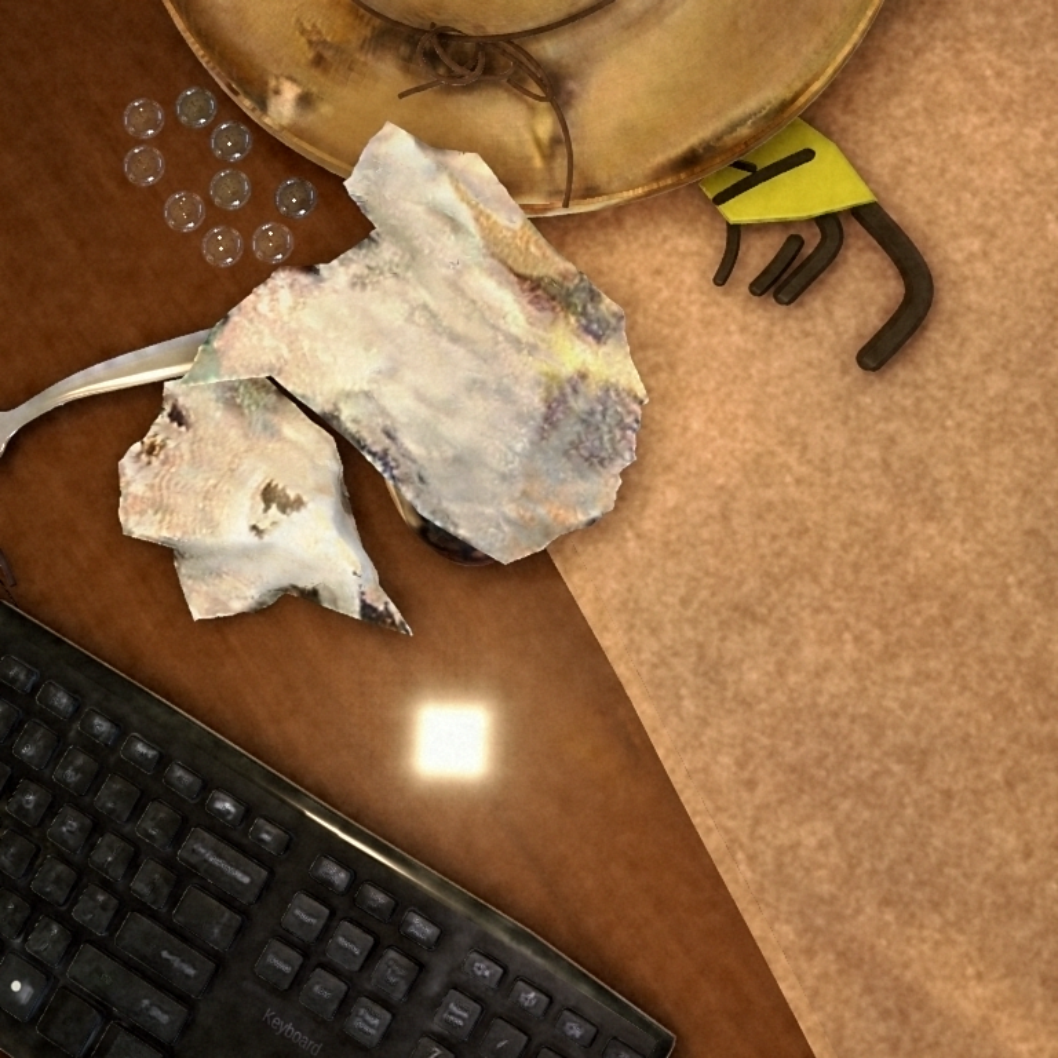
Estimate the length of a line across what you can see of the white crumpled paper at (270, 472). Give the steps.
Real size ~ 8.4 cm
Opposite edges: (261, 608), (276, 387)
Size in the image = sqrt((276 - 261)**2 + (608 - 387)**2) = 222 px
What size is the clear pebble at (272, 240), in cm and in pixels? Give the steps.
Real size ~ 1.7 cm
Opposite edges: (272, 220), (272, 264)
Size in the image = 264 - 220 = 44 px
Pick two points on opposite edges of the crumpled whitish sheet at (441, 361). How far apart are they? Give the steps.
Real size ~ 10.8 cm
Opposite edges: (381, 472), (523, 210)
Size in the image = sqrt((523 - 381)**2 + (472 - 210)**2) = 298 px
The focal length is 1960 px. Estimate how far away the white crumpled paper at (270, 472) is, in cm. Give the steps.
Depth = focal length * real size / size in the image = 1960 * 8.4 / 222 = 74.2 cm
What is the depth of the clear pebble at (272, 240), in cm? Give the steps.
Depth = focal length * real size / size in the image = 1960 * 1.7 / 44 = 75.7 cm
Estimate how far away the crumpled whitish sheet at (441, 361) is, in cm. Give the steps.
Depth = focal length * real size / size in the image = 1960 * 10.8 / 298 = 71.0 cm
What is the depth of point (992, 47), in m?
0.751
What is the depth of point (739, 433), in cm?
73.3
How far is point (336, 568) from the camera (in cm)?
71.1
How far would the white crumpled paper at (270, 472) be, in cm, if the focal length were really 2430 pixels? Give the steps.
Depth = focal length * real size / size in the image = 2430 * 8.4 / 222 = 91.9 cm
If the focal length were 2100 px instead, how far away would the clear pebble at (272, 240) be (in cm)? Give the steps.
Depth = focal length * real size / size in the image = 2100 * 1.7 / 44 = 81.1 cm
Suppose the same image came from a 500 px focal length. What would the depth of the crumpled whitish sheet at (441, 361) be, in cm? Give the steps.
Depth = focal length * real size / size in the image = 500 * 10.8 / 298 = 18.1 cm
